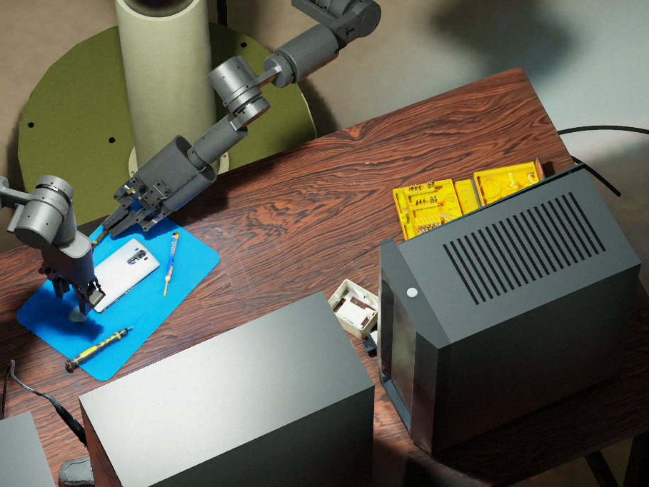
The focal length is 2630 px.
Relative to the camera, point (187,252) sits at a depth of 4.44 m.
From the lens, the cream switch box at (354,320) is about 4.38 m away.
Of point (415,88) and point (317,186), the more distant from the viewpoint is point (415,88).
The distance from the camera to point (21,181) is 5.39 m.
Looking at point (470,52) and the computer case at (560,306), what sits nearer the lens is the computer case at (560,306).
Relative to the camera, the phone back cover at (115,268) sits at a depth of 4.42 m.
The scene depth at point (496,108) is 4.59 m.
Point (124,13) sits 4.47 m from the camera.
